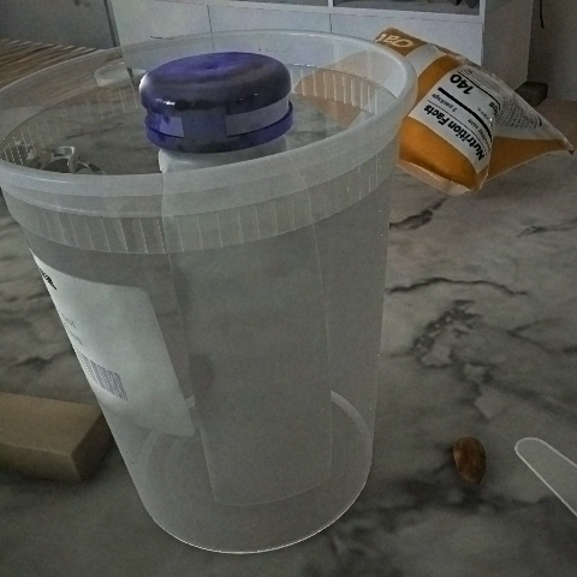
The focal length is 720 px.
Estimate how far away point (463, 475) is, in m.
0.24
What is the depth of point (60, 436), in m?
0.26
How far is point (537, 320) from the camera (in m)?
0.32
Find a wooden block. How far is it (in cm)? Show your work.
Location: (22, 436)
Edge pixels: (8, 470), (19, 394)
Apparent size = √((19 − 8)² + (470 − 394)²) = 77 px
True size ≈ 2.9 cm
Distance from the camera = focal length × true size ÷ apparent size = 720 × 2.9 ÷ 77 = 27.1 cm
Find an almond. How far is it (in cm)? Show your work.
Location: (476, 456)
Edge pixels: (455, 464), (486, 456)
Apparent size = √((486 − 455)² + (464 − 456)²) = 32 px
True size ≈ 1.1 cm
Distance from the camera = focal length × true size ÷ apparent size = 720 × 1.1 ÷ 32 = 24.8 cm
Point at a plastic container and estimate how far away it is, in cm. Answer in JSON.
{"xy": [251, 390], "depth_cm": 18.5}
